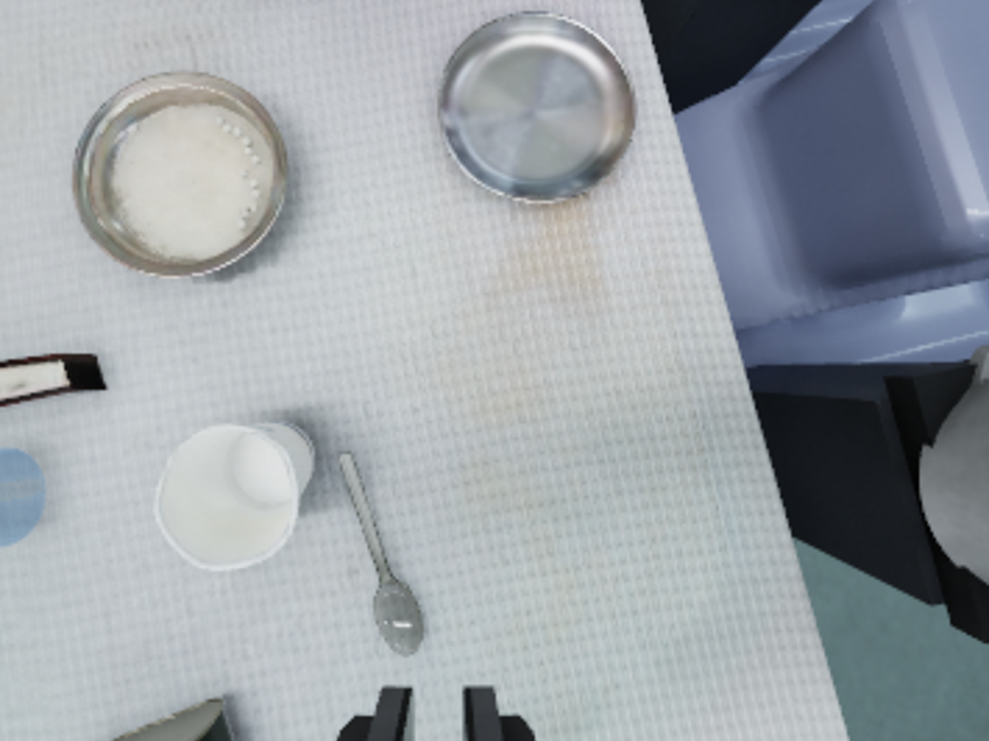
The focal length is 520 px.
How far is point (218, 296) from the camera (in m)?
0.361
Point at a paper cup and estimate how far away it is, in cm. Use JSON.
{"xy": [246, 511], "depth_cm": 32.7}
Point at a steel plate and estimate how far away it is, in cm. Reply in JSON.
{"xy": [525, 104], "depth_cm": 37.5}
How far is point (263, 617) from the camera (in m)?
0.342
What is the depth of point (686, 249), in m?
0.367
